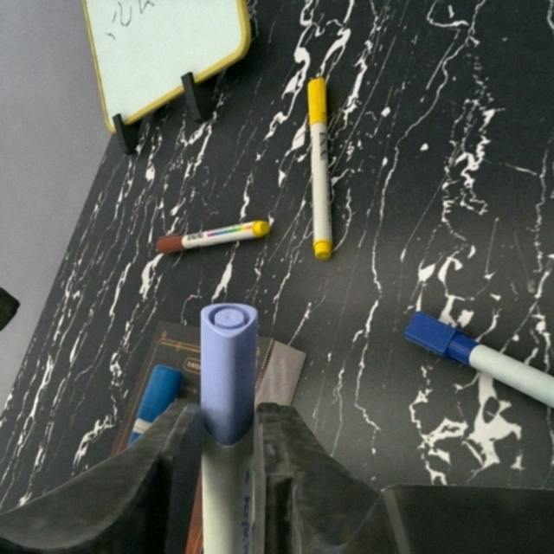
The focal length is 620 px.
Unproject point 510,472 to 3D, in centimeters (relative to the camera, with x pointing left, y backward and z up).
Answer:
(-8.3, -22.1, -7.0)

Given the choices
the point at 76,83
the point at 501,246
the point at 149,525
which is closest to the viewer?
the point at 149,525

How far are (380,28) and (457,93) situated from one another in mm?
106

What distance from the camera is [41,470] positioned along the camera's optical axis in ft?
1.775

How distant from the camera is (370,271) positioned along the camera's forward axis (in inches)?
12.46

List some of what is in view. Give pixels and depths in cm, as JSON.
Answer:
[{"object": "dark blue cap", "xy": [449, 344], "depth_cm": 24.8}, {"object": "reddish-brown marker cap", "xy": [170, 245], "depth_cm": 48.9}, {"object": "black whiteboard stand", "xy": [200, 106], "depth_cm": 55.1}, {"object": "light blue cap", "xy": [234, 402], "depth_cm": 13.0}, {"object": "white pen", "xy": [325, 225], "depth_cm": 34.8}, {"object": "white marker", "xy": [512, 372], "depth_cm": 22.3}]

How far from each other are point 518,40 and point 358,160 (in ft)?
0.339

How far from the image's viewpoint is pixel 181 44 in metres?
0.559

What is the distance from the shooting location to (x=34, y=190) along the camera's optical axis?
758mm

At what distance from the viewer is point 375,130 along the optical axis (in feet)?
1.180

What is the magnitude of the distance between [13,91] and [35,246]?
0.189m

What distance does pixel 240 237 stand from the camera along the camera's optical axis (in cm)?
41.7

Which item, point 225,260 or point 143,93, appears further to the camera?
point 143,93

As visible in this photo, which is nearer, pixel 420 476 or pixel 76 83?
pixel 420 476

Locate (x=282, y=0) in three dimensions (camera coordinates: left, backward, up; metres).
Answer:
(-0.005, -0.533, 0.238)

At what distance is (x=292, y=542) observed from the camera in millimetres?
93

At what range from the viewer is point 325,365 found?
315mm

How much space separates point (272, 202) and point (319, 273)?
0.289ft
